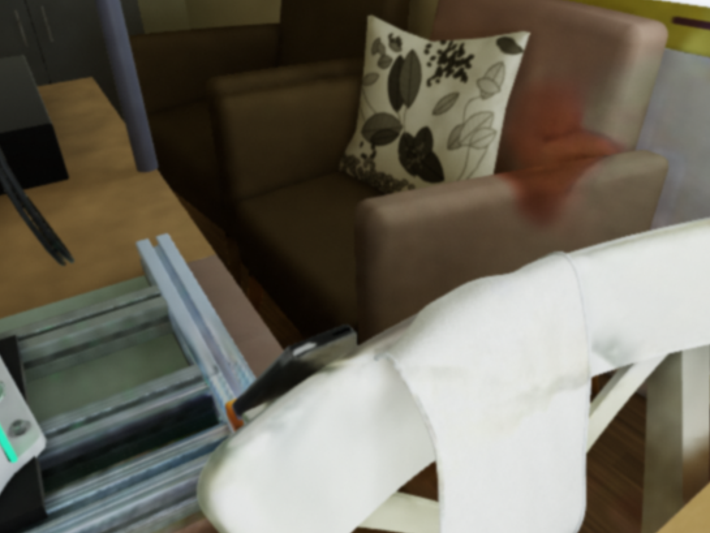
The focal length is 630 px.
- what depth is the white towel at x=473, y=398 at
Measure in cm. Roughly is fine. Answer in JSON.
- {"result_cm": 36}
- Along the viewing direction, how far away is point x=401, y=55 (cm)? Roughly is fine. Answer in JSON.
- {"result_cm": 146}
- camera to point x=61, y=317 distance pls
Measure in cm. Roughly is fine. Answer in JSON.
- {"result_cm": 59}
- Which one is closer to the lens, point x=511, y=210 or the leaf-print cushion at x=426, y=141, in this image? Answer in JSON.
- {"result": "point x=511, y=210"}
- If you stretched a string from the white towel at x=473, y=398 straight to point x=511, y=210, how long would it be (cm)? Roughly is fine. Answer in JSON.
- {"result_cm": 74}
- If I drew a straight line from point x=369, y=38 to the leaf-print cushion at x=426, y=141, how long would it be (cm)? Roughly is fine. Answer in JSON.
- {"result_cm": 35}
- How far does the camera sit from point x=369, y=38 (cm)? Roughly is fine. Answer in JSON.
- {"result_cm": 153}
